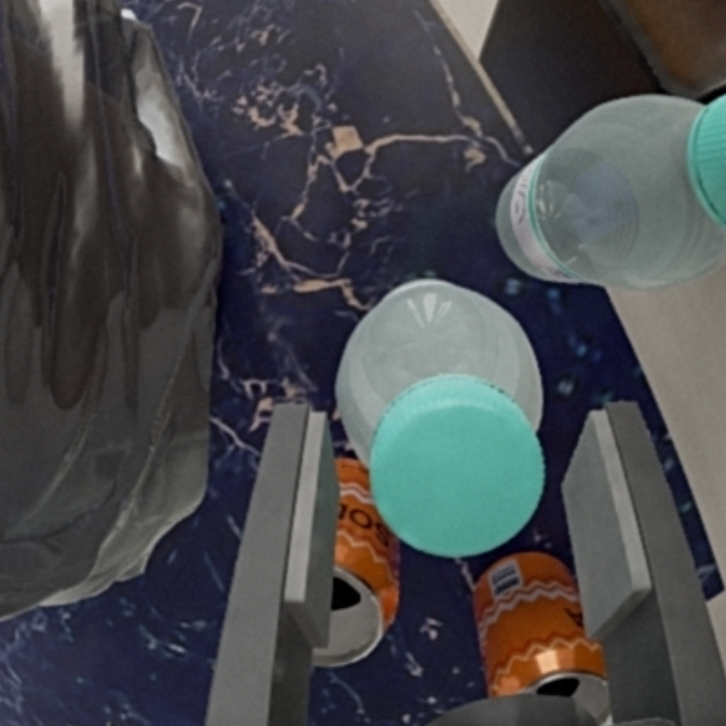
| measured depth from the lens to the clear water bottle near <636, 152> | 0.12 m |
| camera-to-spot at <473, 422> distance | 0.09 m |
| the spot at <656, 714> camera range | 0.06 m |
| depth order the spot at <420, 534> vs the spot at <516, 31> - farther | the spot at <516, 31> |
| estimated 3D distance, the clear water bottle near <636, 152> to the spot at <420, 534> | 0.10 m |
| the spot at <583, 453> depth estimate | 0.10 m |
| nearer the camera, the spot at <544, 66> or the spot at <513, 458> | the spot at <513, 458> |
